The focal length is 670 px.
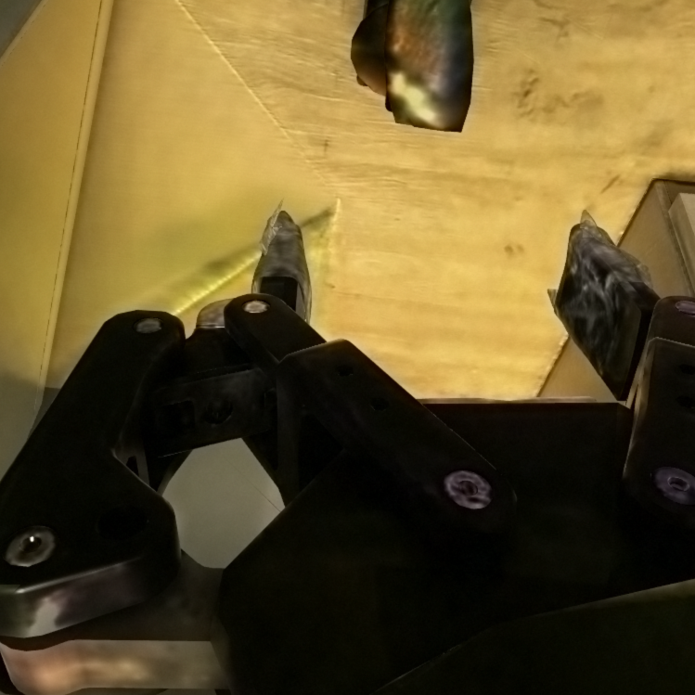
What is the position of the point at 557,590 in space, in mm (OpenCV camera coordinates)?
(23, 27, 75)

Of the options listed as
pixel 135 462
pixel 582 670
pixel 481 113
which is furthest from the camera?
pixel 481 113

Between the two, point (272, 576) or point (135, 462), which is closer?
point (272, 576)

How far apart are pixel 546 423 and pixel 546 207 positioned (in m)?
0.52

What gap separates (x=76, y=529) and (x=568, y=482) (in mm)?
61

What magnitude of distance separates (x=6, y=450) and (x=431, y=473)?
738 mm

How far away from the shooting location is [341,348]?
103 mm

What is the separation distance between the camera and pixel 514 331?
0.72m

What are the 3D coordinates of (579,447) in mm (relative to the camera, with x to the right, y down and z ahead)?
(33, 14, 96)

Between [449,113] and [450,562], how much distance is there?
32.7cm

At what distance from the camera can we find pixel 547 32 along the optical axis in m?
0.45

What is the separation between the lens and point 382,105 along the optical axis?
0.51 metres

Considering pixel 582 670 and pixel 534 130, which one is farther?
pixel 534 130

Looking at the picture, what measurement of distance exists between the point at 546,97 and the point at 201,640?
0.50 meters

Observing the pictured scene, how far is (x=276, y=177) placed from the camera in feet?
1.88

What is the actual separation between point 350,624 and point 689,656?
0.04m

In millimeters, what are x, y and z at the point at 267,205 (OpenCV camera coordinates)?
(-72, -129, 599)

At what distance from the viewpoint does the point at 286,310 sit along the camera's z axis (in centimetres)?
12.0

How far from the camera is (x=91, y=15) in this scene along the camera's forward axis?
0.40 m

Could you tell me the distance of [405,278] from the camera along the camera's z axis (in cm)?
66.7

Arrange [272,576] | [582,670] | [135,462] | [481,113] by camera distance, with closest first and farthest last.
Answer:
[582,670] → [272,576] → [135,462] → [481,113]

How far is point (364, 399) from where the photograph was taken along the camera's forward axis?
9.3cm
